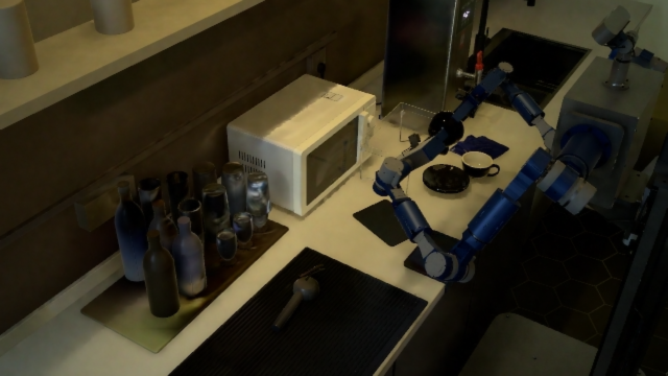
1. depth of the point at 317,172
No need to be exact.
2.2 metres
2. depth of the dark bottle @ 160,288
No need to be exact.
1.8 metres
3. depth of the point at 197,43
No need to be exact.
2.0 metres
